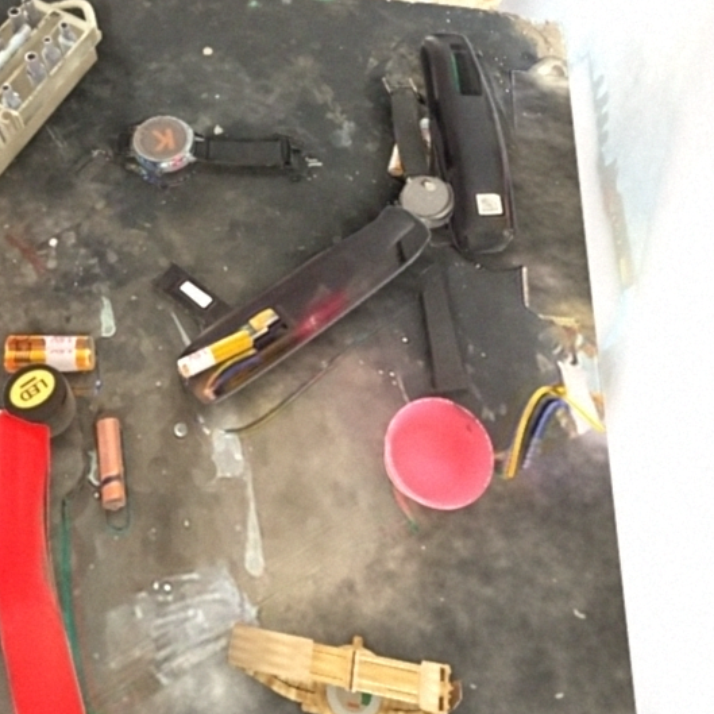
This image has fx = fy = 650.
Operator: farther from camera: the gold wristwatch at x=377, y=683 than the pink bowl at x=439, y=429?
Robot: No
Operator: Guess how far the spot at x=487, y=231 is from the lens.
Robot: ~42.5 centimetres
Operator: Please tell me whether the spot at x=423, y=471 or the spot at x=416, y=107 is farther from the camera.
Robot: The spot at x=416, y=107
Operator: Depth estimate for the black plastic casing at x=473, y=228, please.
Robot: ~42.4 centimetres
Operator: What is the distance between the camera and the spot at x=471, y=84?
Robot: ~45.7 centimetres
Operator: In terms of depth, which comes first from the camera: the spot at x=19, y=431 or the spot at x=417, y=466?
Robot: The spot at x=19, y=431
